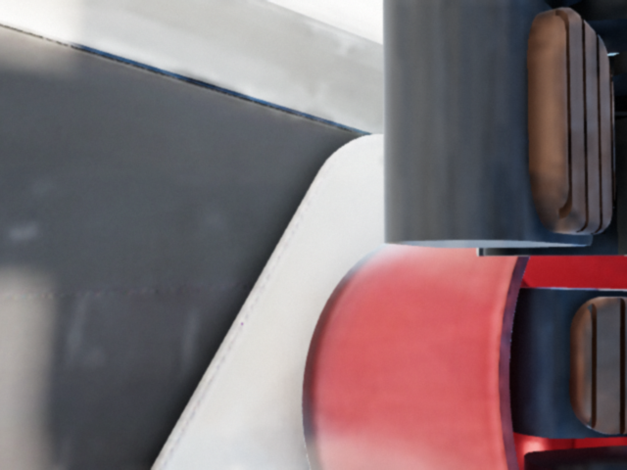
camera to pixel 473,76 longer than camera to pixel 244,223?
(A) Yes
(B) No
B
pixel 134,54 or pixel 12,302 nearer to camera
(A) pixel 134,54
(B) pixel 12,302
B
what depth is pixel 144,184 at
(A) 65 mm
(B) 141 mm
B
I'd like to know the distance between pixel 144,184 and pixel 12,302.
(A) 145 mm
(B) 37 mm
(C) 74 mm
B
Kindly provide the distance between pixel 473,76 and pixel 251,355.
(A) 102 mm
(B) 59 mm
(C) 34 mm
A
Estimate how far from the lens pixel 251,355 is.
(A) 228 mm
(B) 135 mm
B
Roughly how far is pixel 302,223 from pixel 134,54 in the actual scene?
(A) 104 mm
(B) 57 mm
B
